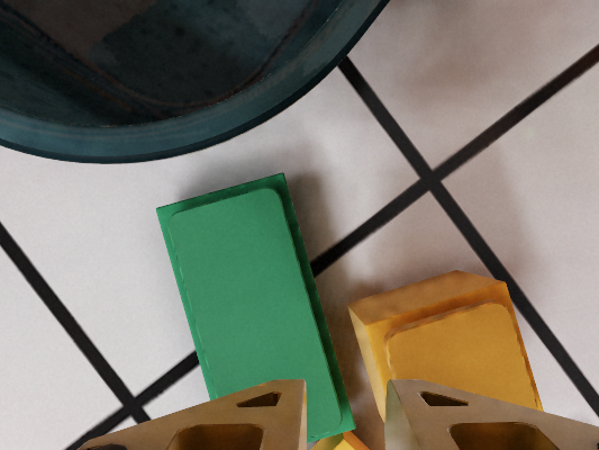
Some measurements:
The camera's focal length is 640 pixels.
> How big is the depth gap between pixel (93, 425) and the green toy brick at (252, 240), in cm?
2.3
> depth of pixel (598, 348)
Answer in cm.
17.5
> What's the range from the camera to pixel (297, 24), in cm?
16.5
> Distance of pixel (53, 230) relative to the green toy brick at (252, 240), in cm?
5.9
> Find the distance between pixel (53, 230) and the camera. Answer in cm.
17.2
